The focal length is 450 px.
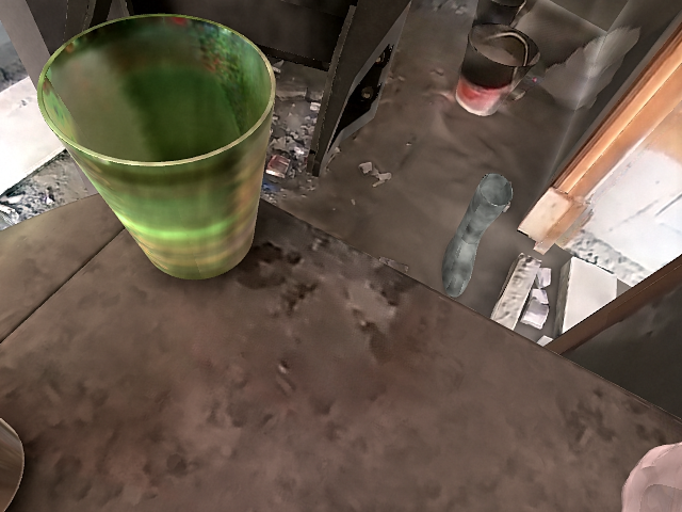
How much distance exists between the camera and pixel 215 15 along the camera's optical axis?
0.214 m

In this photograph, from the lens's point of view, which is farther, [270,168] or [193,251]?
[270,168]

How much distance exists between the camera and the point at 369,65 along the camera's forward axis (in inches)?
7.15

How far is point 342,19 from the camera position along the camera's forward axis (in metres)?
0.205

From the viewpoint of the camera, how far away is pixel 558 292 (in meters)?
1.596

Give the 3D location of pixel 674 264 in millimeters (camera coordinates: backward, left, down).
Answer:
(-511, -382, 9)

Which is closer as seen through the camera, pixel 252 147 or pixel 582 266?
pixel 252 147

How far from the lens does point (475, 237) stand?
59.21 inches

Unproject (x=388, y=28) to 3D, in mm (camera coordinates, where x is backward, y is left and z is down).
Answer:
(-178, -19, -91)

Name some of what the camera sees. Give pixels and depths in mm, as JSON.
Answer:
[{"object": "green cup", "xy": [114, 97], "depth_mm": 158}]

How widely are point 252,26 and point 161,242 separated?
0.122 meters

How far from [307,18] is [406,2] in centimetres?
5.1

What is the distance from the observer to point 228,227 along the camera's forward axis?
0.530ft

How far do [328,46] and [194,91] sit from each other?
79 millimetres

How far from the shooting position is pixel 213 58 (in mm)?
159

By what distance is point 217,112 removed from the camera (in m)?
0.177

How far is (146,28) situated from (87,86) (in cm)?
2.8

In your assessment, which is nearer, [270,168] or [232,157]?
[232,157]
